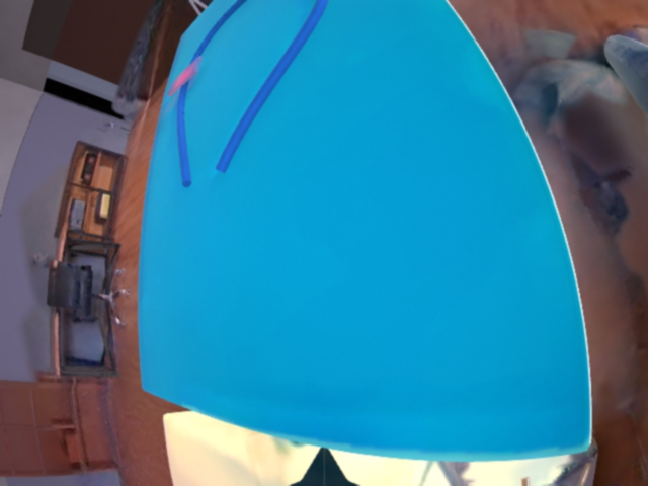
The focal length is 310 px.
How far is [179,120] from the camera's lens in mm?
172

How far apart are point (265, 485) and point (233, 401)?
3.8cm

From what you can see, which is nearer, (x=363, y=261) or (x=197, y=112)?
(x=363, y=261)

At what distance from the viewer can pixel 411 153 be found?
76 mm

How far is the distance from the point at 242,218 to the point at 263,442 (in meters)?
0.089

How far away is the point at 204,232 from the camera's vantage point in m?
0.131

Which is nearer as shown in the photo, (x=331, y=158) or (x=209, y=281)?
(x=331, y=158)

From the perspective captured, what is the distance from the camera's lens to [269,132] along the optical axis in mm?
115

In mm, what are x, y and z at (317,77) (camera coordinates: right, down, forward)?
(-2, -61, 104)

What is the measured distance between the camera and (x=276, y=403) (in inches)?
3.51

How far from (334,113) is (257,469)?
0.132 metres

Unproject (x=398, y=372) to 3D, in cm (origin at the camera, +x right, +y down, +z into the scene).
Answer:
(1.8, 3.0, 6.8)

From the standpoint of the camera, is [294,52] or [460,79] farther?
[294,52]

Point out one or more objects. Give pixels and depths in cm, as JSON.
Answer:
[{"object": "blue cord", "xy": [224, 162], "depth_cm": 12.6}]

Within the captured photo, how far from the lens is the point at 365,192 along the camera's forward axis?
0.083 meters

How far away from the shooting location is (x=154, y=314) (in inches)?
6.06

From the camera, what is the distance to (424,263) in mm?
70

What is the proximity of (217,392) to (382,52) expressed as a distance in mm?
137
